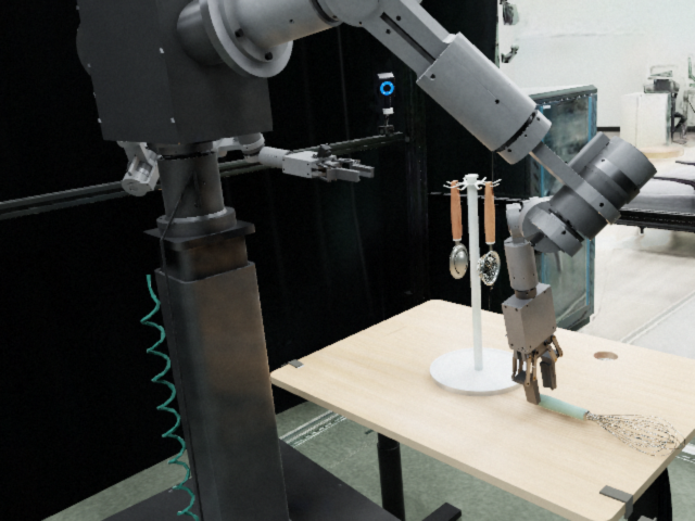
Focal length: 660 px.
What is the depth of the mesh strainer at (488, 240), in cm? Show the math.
Real size ≈ 21.0 cm
Edge pixels: (488, 181), (488, 285)
Size in the image = 285 - 181 = 104 px
Distance = focal length · real size / size in the image = 660 · 21.0 / 104 = 133.3 cm
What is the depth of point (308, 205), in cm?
256.3
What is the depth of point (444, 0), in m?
2.44
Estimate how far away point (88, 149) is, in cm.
199.3
